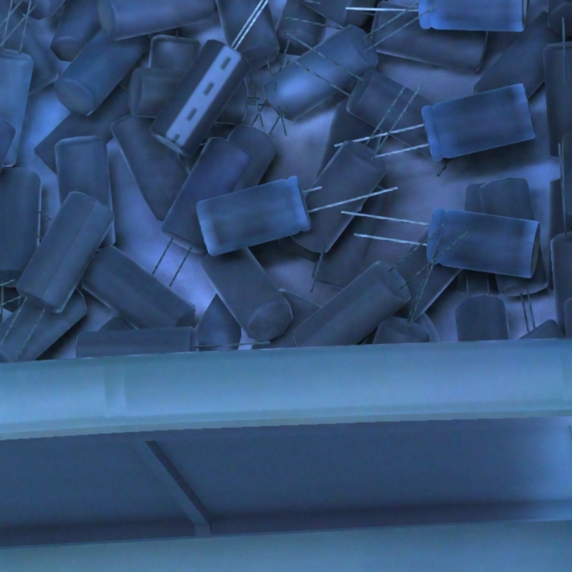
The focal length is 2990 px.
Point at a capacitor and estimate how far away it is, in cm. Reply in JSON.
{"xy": [211, 97], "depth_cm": 71.2}
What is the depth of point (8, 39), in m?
0.737
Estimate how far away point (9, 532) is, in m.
0.693
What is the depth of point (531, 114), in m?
0.728
